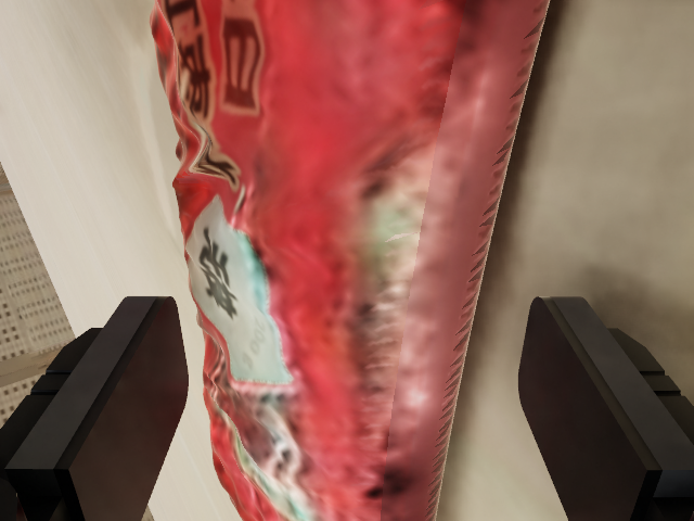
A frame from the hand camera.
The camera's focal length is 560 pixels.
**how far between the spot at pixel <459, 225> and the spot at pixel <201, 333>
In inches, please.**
About 8.7 inches.

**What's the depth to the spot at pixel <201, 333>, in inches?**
About 11.6 inches.

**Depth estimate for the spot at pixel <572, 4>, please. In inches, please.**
About 3.6 inches.

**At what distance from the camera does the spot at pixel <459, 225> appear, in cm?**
About 10.0 centimeters.

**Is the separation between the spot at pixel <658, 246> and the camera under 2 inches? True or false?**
False.

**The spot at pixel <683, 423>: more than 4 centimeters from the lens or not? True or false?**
True.

